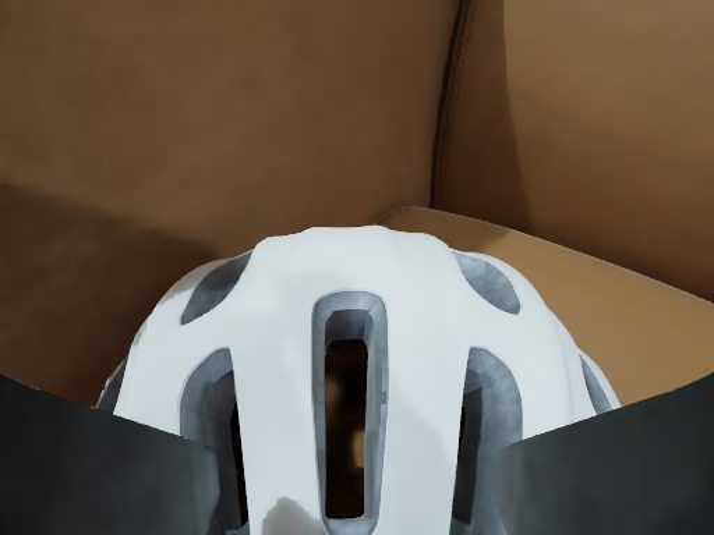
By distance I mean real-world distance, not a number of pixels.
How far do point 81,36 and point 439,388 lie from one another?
157 mm

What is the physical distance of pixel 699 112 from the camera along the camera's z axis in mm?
316

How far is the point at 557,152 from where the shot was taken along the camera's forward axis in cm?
38.8

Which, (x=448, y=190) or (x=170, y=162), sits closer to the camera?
(x=170, y=162)

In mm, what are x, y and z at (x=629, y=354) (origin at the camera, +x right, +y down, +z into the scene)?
(168, 54, 312)

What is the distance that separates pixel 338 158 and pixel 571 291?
0.607 feet

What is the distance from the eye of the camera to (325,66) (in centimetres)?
27.7

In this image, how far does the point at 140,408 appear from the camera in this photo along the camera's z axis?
0.144 m

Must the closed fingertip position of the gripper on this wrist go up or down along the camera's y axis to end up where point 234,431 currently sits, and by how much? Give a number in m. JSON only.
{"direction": "down", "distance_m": 0.043}

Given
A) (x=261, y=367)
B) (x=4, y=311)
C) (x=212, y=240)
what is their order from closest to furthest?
(x=261, y=367), (x=4, y=311), (x=212, y=240)

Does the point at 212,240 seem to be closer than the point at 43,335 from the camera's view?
No

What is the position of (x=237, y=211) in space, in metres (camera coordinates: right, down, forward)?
(-0.064, -0.030, 0.271)

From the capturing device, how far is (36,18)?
0.150 meters

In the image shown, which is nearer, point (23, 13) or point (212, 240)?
point (23, 13)

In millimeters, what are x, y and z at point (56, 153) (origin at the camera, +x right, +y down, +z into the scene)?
(-104, -39, 174)

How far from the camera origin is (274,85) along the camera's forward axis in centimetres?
24.9

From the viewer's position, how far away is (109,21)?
16.8 centimetres

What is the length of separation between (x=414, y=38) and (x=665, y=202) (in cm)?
21.2

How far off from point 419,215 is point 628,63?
0.186 meters

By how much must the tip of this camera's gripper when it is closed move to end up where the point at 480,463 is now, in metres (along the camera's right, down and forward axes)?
(0.034, 0.012, 0.034)

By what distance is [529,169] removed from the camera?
0.415 meters

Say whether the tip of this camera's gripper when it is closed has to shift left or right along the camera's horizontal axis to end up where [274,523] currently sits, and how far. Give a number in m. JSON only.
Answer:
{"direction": "left", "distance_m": 0.019}

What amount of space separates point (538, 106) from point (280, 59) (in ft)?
0.703

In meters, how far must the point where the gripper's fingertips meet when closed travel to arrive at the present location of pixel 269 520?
0.031

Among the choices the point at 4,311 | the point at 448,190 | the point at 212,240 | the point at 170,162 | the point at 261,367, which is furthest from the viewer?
the point at 448,190

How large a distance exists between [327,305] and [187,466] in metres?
0.084

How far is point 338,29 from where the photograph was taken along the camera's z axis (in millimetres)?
272
